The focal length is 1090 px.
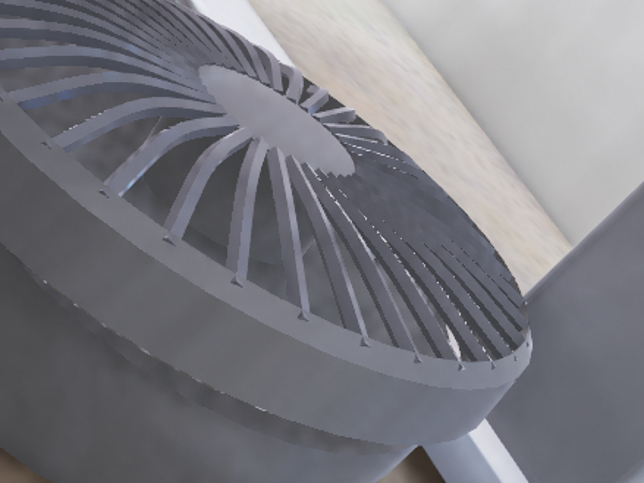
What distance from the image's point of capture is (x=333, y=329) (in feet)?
0.823

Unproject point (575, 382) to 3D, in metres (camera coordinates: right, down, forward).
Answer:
(0.089, 0.049, 0.381)

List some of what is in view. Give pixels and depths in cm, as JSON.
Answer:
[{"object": "fan", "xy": [79, 231], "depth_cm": 24.0}]

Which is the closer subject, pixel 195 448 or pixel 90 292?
pixel 90 292

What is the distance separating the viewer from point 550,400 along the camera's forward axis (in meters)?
0.386

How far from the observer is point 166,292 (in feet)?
0.788

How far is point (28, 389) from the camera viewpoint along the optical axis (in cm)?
26.7

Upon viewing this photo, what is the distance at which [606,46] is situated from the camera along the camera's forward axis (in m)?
0.770

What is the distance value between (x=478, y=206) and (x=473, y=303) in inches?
15.51

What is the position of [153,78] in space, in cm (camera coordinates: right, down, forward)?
(-4.4, -4.3, 29.0)

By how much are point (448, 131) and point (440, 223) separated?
1.444ft

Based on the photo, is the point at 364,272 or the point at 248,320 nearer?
the point at 248,320

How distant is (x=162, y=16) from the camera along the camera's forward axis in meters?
0.349

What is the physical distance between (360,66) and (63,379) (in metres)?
0.510

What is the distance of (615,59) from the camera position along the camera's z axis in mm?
763

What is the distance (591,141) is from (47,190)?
584 millimetres

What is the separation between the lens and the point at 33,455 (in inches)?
11.24

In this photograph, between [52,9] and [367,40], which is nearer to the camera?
[52,9]
